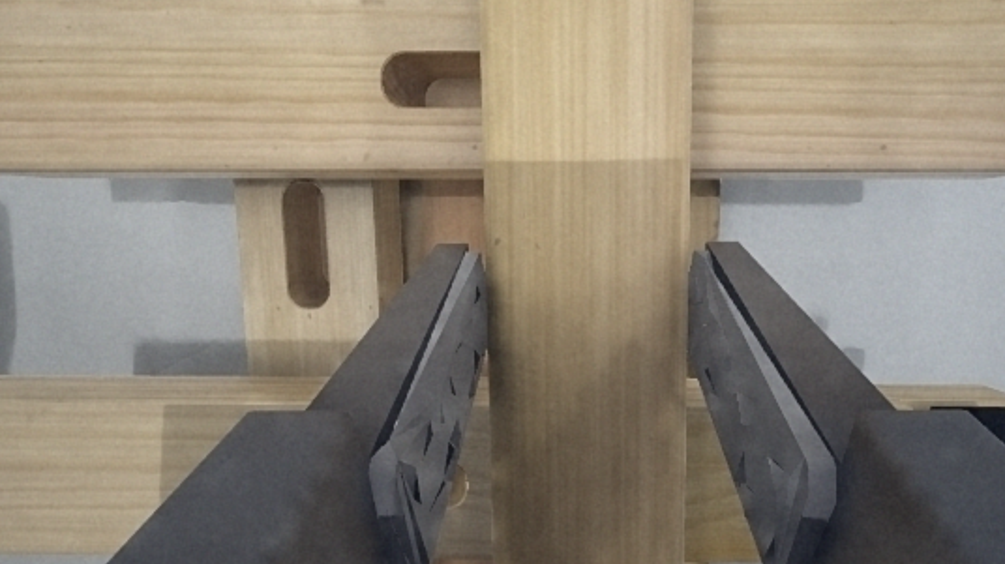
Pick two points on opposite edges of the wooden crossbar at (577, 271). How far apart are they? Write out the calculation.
Physical size ≈ 2.7 cm
Endpoints: (486, 271), (688, 271)
Size in pixels = 688 - 486 = 202 px
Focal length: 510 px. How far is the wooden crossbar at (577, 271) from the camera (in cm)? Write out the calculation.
Distance from the camera = focal length · physical size / size in pixels = 510 · 2.7 / 202 = 6.8 cm
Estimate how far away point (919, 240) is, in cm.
16.6
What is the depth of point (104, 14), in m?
0.096
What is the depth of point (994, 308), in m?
0.168
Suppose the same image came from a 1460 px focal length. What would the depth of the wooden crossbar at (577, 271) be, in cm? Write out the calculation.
Distance from the camera = focal length · physical size / size in pixels = 1460 · 2.7 / 202 = 19.5 cm
